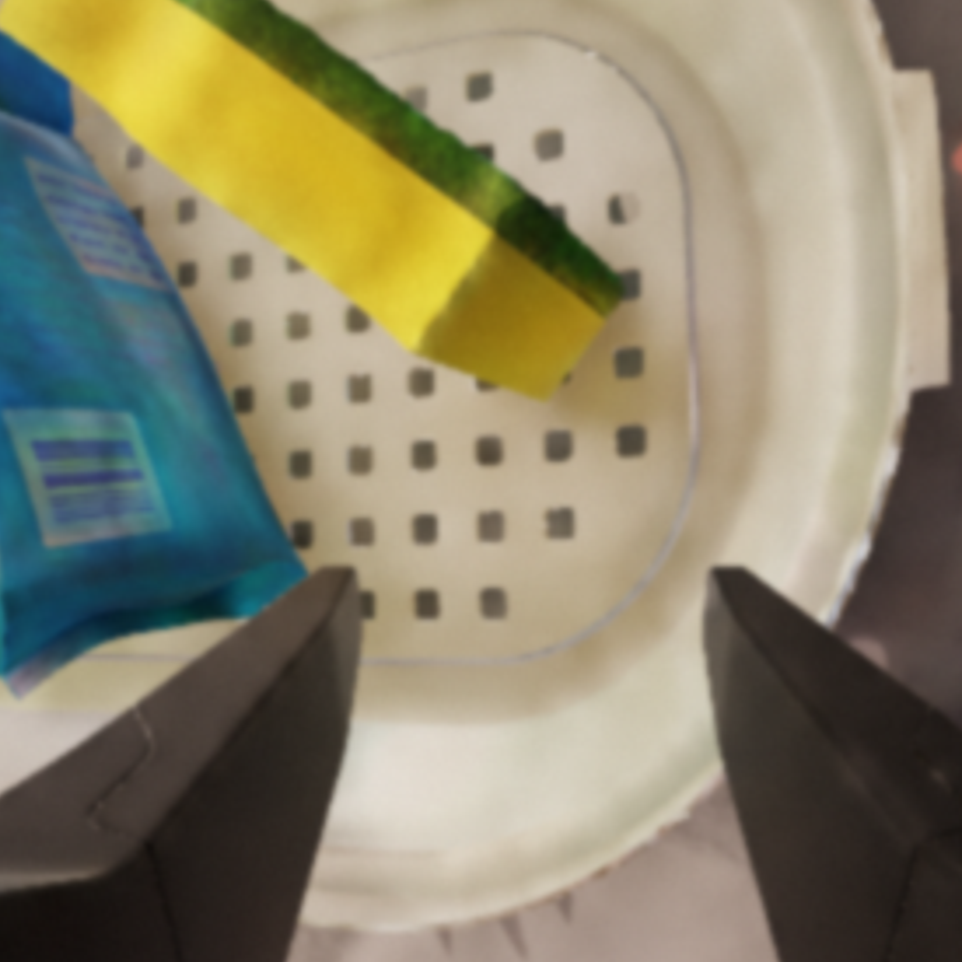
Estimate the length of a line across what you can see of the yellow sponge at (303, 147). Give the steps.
Real span ≈ 2.9 cm
Endpoints: (246, 223), (363, 68)
Span in pixels = √((363 - 246)² + (223 - 68)²) = 194 px
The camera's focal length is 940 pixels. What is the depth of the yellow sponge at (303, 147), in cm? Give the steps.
Depth = focal length · real span / span in pixels = 940 · 2.9 / 194 = 14.1 cm
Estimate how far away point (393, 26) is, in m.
0.221
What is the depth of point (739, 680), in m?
0.096
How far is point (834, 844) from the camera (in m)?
0.076
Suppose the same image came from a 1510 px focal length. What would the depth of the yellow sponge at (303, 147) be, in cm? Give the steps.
Depth = focal length · real span / span in pixels = 1510 · 2.9 / 194 = 22.6 cm
